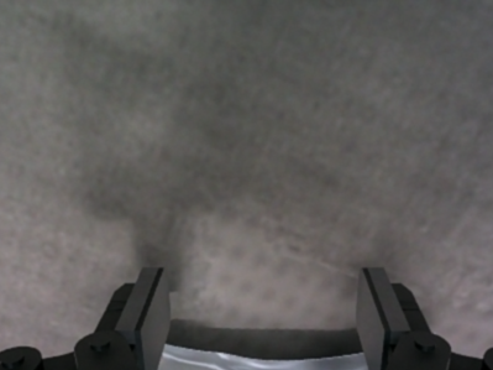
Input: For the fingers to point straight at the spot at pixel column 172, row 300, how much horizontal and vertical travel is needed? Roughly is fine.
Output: left: 3 centimeters and down: 1 centimeter
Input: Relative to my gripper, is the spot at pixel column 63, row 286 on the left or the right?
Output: left
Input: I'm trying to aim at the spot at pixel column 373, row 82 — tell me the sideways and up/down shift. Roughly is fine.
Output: right: 3 centimeters and up: 6 centimeters
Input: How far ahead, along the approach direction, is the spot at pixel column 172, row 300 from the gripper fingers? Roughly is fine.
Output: 1 centimeter
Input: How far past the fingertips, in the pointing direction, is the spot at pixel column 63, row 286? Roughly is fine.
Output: 1 centimeter
